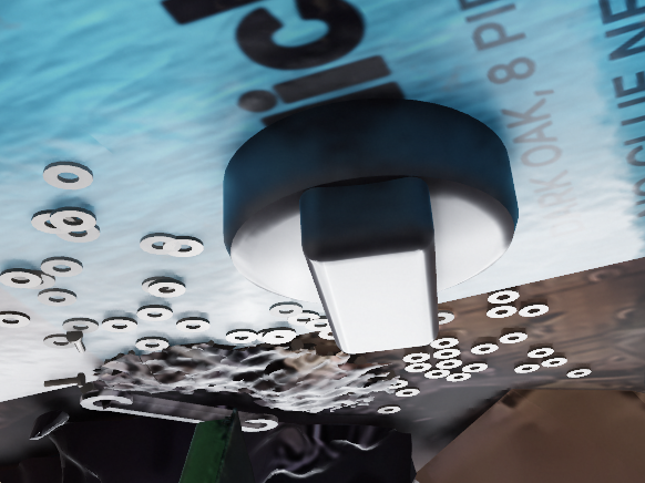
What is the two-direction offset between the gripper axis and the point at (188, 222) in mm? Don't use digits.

left fifty-five millimetres and up twenty millimetres

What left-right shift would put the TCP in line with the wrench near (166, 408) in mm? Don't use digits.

left eighty-one millimetres

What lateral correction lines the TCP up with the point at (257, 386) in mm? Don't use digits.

left fifty-four millimetres

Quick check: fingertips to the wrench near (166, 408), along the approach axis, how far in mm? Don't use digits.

ninety-two millimetres

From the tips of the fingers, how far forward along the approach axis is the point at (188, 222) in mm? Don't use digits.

forty-four millimetres

